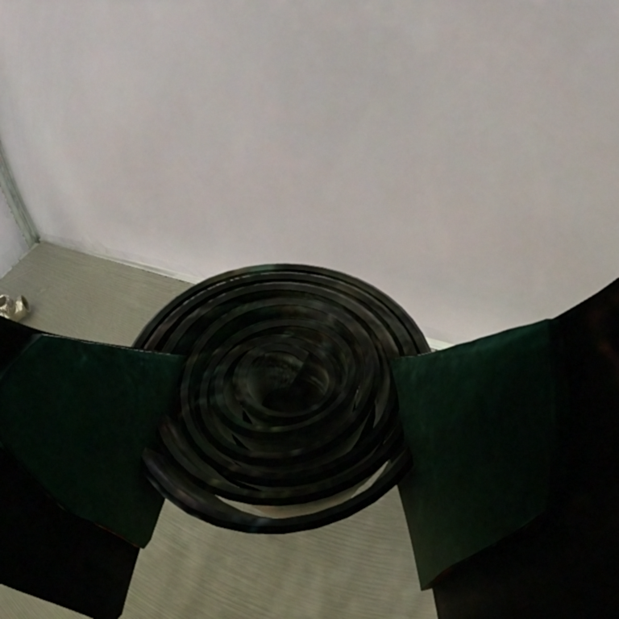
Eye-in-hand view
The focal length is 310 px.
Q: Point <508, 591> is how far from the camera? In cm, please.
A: 2.2 cm.
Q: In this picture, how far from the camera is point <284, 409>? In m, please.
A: 0.094 m.
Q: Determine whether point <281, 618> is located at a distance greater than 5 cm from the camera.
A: Yes.
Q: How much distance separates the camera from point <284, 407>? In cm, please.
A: 9.5 cm.
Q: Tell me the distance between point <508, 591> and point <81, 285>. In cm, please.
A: 42.8 cm.
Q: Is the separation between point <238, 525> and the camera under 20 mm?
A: No.
